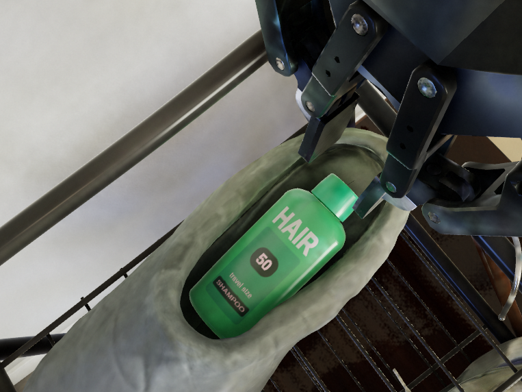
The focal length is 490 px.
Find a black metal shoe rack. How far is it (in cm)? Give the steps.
Pixel: (66, 192)
Edges: (96, 154), (115, 179)
Span in pixels = √((115 - 96)² + (179 - 154)²) = 31 px
True span ≈ 1.3 cm
Distance from the camera = focal length × true span / span in pixels = 490 × 1.3 / 31 = 20.5 cm
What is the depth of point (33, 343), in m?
0.30
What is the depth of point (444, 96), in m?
0.13
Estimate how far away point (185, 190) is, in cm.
108.7
